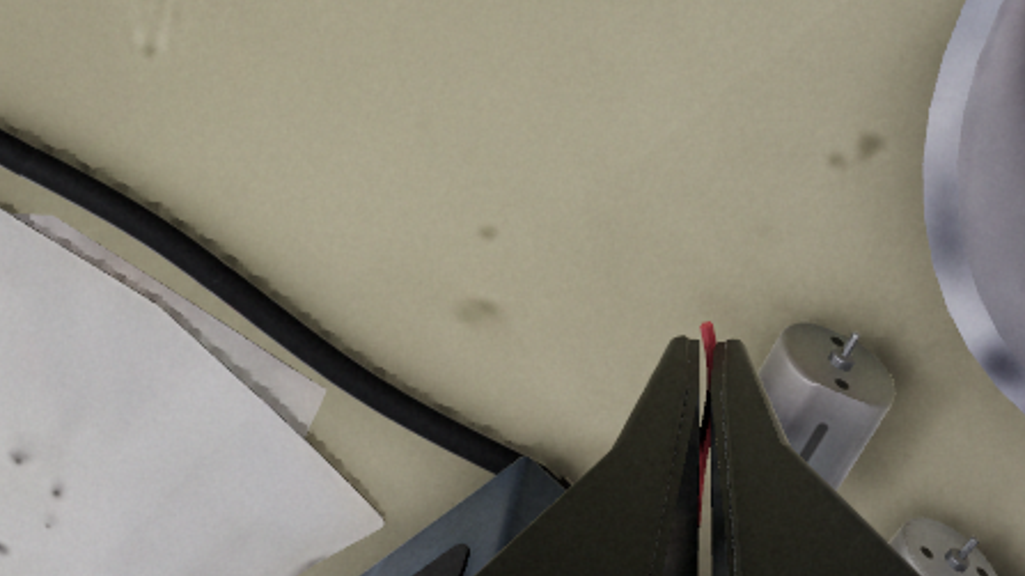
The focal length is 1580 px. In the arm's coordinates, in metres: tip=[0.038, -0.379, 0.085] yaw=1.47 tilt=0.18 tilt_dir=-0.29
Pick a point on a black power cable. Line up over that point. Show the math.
Black power cable: pixel (202, 258)
Spot straight below the gripper: (740, 55)
Offset right in the image ~ -0.100 m
Offset up in the image ~ -0.039 m
Image right, in the arm's axes = (cos(yaw), sin(yaw)) = (cos(1.47), sin(1.47)) = (0.101, 0.995)
Image up, in the arm's axes = (-sin(yaw), cos(yaw)) = (-0.995, 0.101)
Move = offset right * image right + offset up * image up = -0.100 * (0.101, 0.995) + (-0.039) * (-0.995, 0.101) = (0.029, -0.103) m
New position = tip + move = (0.038, -0.379) + (0.029, -0.103) = (0.067, -0.482) m
Length of the move = sqrt(0.029**2 + (-0.103)**2) = 0.107 m
Lined up already (within 0.02 m)? 0.107 >= 0.02, so no
